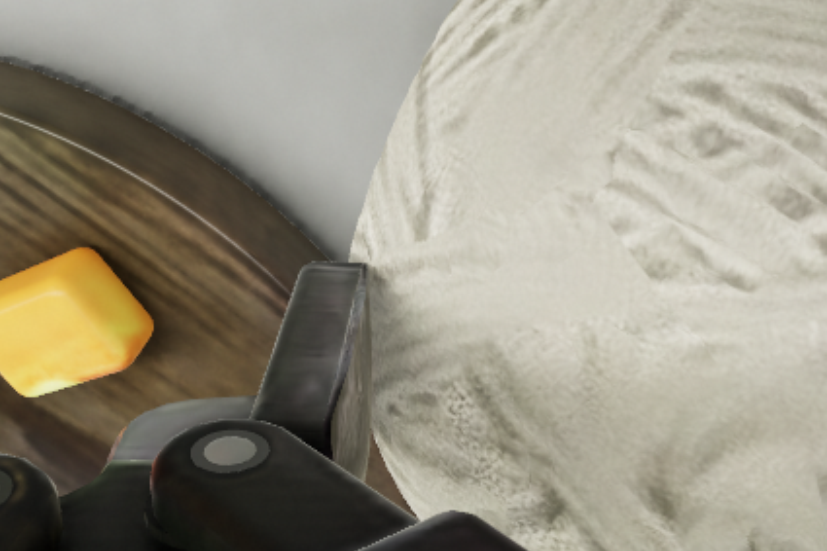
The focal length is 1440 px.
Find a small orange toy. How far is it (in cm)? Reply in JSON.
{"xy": [98, 335], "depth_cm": 19.6}
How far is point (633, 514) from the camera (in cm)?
14.0
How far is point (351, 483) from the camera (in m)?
0.106
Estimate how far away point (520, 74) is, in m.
0.137
